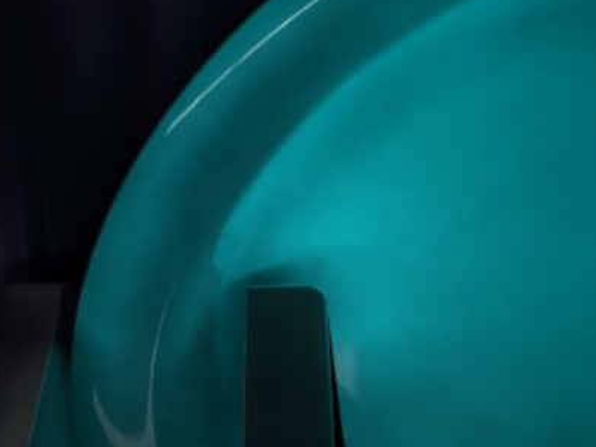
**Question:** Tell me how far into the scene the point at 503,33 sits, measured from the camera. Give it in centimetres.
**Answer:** 9.4

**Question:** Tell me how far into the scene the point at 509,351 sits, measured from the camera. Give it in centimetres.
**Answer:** 12.1

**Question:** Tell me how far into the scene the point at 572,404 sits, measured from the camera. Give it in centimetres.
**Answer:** 12.9

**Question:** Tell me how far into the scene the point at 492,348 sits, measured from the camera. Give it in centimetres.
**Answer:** 11.9

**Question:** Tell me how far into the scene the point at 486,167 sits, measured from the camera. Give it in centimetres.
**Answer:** 10.4

